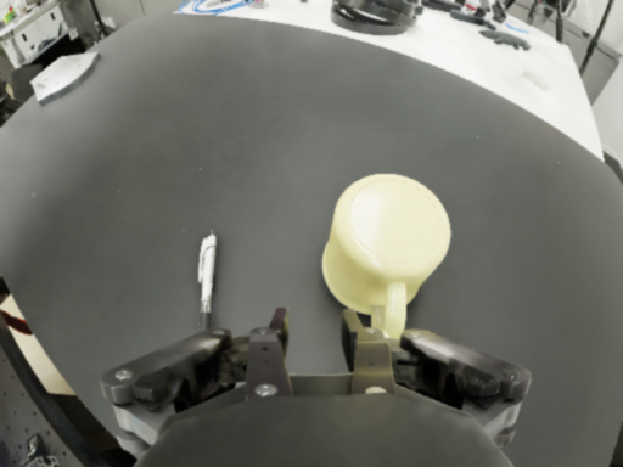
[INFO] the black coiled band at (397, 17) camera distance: 0.523 metres
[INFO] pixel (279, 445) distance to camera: 0.026 metres
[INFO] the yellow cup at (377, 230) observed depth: 0.196 metres
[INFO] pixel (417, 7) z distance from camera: 0.628 metres
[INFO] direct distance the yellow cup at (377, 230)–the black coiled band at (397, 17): 0.592 metres
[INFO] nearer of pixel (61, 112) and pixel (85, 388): pixel (85, 388)
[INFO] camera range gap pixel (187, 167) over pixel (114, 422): 0.138 metres
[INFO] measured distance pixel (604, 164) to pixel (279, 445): 0.668 metres
